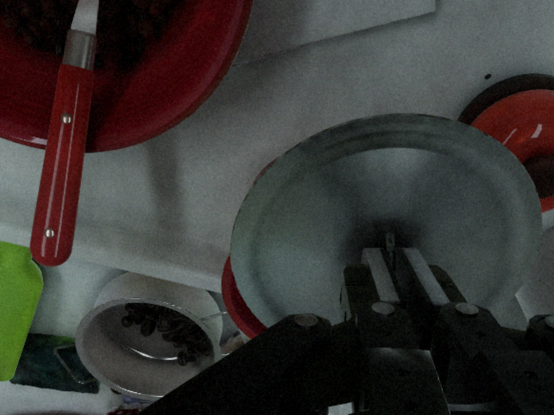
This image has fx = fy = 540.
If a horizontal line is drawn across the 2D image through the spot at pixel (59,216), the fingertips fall below it.
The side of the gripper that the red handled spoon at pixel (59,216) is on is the left.
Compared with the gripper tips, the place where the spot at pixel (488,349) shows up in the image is lower.
